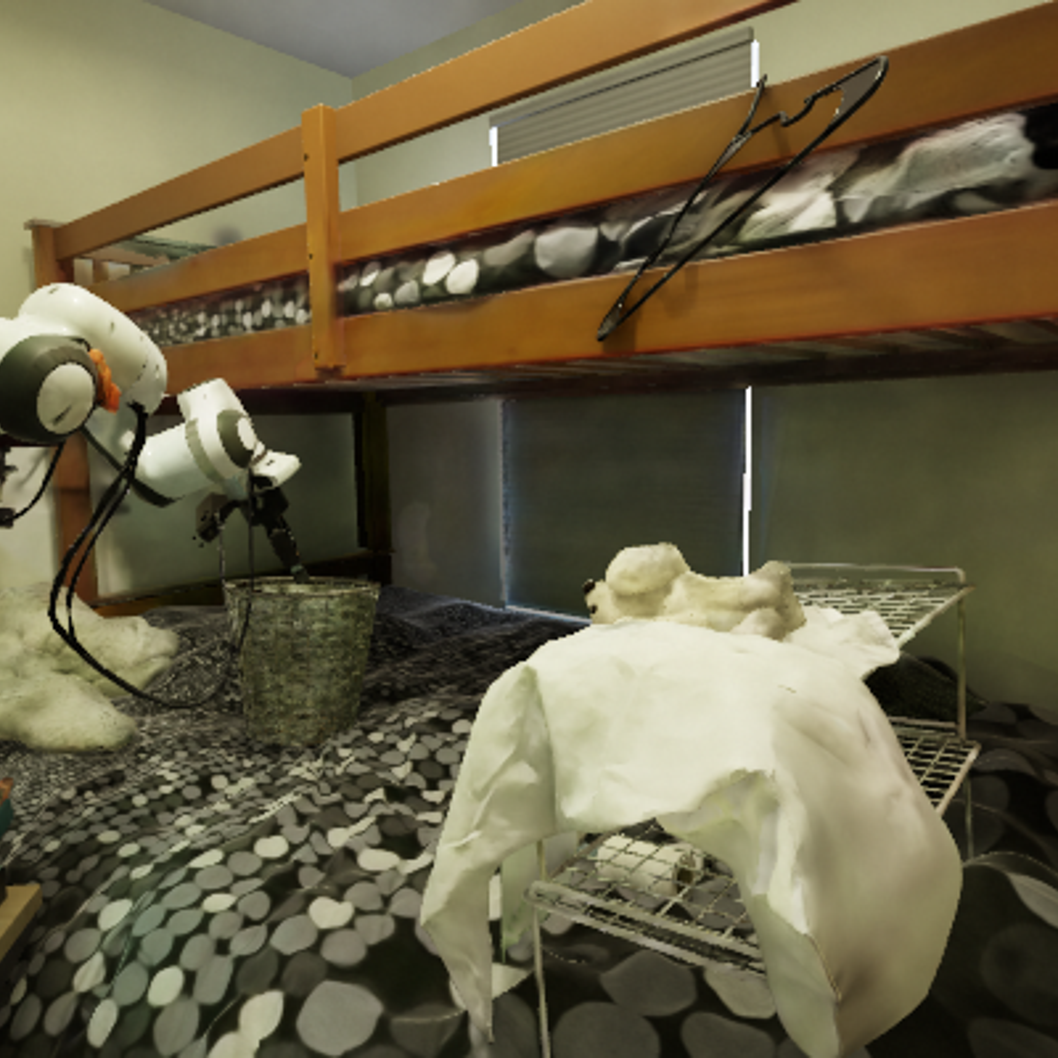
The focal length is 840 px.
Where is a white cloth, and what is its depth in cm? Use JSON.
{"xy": [871, 908], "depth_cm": 49.1}
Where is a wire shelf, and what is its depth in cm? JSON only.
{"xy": [961, 646], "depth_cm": 95.2}
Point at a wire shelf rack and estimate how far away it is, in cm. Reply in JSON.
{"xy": [591, 900], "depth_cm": 66.1}
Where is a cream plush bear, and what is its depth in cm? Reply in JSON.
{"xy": [752, 601], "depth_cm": 68.7}
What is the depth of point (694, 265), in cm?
89.7
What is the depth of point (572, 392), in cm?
220.8
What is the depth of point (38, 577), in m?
2.10
